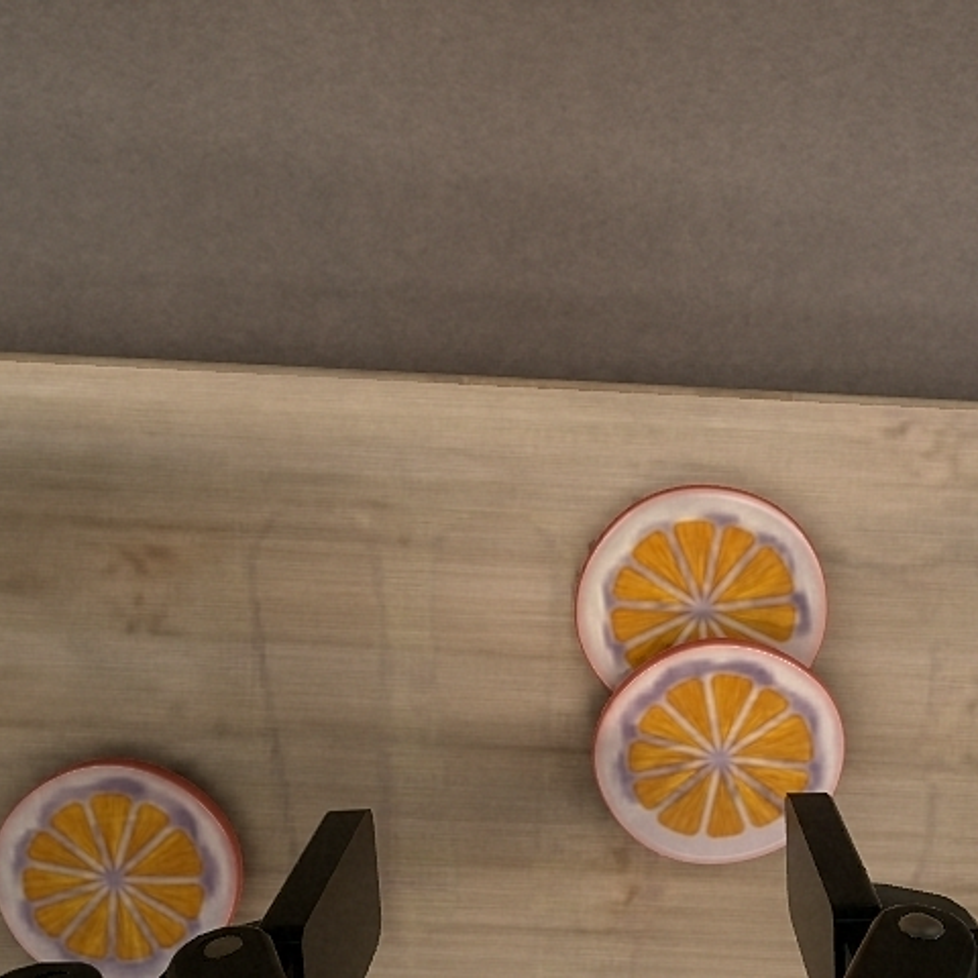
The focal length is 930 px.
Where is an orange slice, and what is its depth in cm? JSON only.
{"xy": [714, 712], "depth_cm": 20.4}
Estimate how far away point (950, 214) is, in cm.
21.8
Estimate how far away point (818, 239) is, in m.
0.218
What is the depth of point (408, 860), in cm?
21.6
